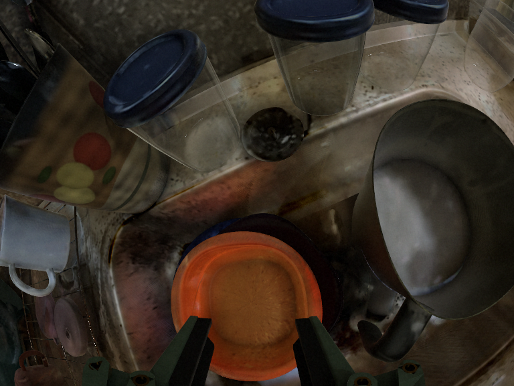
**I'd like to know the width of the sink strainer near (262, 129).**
Something like 6 centimeters.

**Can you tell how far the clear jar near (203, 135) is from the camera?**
I'd estimate 16 centimeters.

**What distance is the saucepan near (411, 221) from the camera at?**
21 centimeters, roughly.

